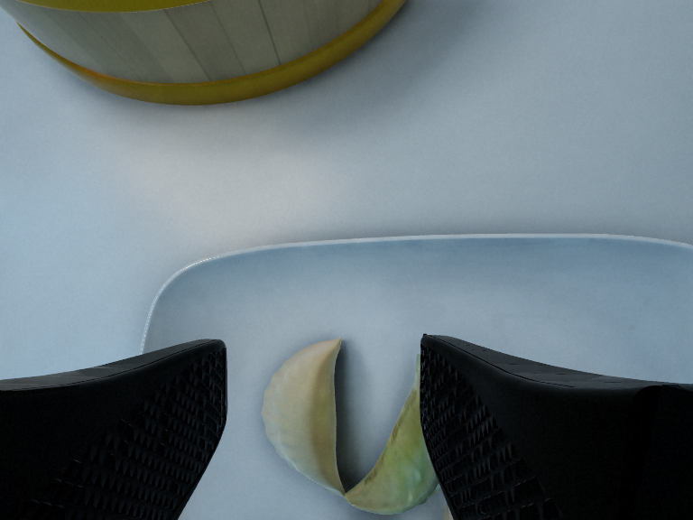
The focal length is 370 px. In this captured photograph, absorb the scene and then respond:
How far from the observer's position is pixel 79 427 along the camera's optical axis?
0.143 feet

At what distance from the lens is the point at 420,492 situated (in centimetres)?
11.8

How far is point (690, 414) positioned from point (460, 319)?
0.442 ft

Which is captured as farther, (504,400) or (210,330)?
(210,330)

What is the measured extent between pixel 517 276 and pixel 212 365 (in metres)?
0.125

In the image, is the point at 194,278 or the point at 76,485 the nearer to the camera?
the point at 76,485

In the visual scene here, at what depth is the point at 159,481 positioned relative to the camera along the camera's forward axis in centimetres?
6.2

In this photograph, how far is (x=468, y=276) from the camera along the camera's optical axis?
0.156 m

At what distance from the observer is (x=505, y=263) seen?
0.152 meters

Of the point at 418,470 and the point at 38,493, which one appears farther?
the point at 418,470

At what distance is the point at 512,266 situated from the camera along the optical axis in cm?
15.3

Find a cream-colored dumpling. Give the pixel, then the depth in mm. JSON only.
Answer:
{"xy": [306, 400], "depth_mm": 130}

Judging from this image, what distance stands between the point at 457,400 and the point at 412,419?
75mm

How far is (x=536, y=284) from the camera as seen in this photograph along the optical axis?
153 millimetres

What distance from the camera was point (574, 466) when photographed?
32 mm

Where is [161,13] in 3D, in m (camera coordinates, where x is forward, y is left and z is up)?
(0.140, 0.071, 0.094)

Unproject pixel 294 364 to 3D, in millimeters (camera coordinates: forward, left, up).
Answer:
(148, 21, -42)

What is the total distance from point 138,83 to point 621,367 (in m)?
0.253
